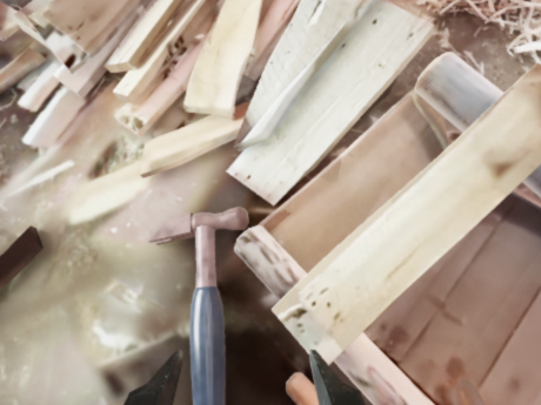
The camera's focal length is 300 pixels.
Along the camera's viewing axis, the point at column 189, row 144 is 36.7 centimetres out.
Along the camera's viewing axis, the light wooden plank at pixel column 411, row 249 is 24.4 centimetres out.
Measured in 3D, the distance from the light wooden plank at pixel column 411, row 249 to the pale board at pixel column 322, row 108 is 17.4 centimetres.
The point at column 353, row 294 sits 23.8 centimetres from the camera.
